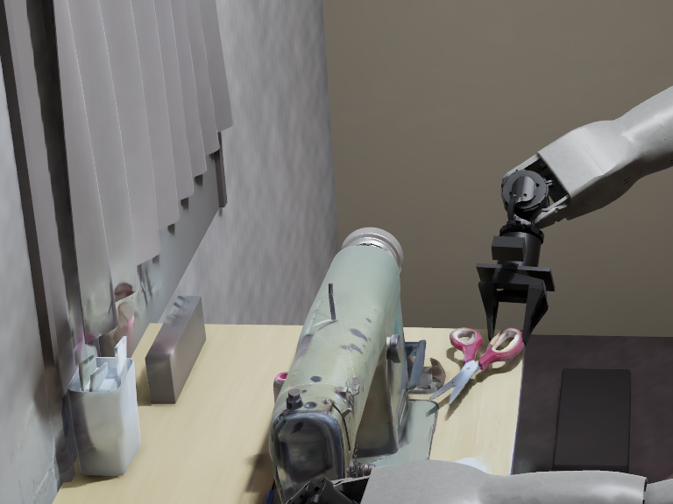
Depth estimate for the pink handled scissors at <467, 348>, please.
[A] 156 centimeters
[B] 253 centimeters
[C] 96 centimeters
[B]
Quick one: depth of pixel <527, 474>?
[A] 182 centimeters
[B] 88 centimeters
[A]
How far are pixel <584, 330> and the pink handled scissors at <467, 348> from each other?
[A] 89 centimeters
[B] 190 centimeters
[B]
Compared to the rectangular box at <182, 353>, how much farther from the lens is pixel <361, 72>?
[A] 851 centimeters
[B] 287 centimeters
[C] 167 centimeters
[D] 495 centimeters
[C]
depth of the white plastic container at <112, 444>
[A] 231 centimeters
[B] 133 centimeters
[A]
